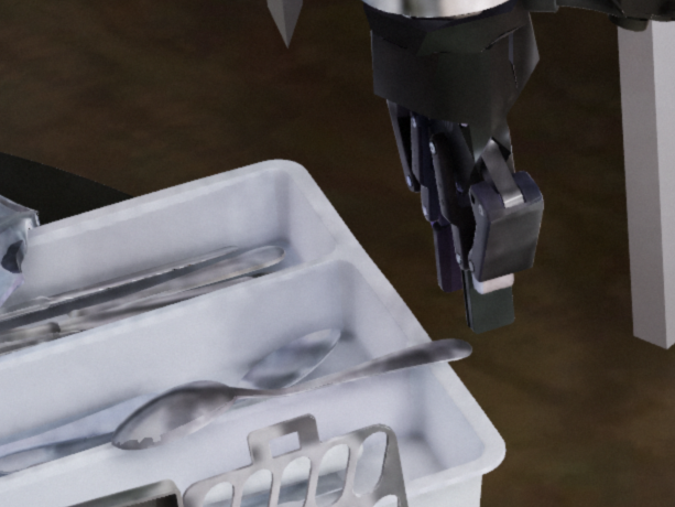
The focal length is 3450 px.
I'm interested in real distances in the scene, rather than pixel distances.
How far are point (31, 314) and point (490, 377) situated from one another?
1.191m

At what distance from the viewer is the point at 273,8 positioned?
339.8cm

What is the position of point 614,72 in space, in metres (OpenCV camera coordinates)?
(0.265, -0.173, 3.298)

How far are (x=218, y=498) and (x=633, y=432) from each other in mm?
1265

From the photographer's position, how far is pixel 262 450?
4.242 feet

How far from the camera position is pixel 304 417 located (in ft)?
4.247

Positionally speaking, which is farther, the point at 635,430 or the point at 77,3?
the point at 77,3

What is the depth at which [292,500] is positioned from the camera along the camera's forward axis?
1609 mm

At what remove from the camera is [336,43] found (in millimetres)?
3389

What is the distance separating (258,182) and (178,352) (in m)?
0.126

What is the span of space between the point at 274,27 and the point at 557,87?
314mm

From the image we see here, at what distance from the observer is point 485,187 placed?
1524 mm

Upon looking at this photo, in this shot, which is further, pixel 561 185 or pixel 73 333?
pixel 561 185

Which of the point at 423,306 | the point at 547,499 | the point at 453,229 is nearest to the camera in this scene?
the point at 453,229

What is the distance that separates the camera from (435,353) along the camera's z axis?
1623 mm

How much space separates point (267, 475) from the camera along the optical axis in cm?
161.0

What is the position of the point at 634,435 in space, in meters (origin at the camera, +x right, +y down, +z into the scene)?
(0.244, 0.150, 2.830)
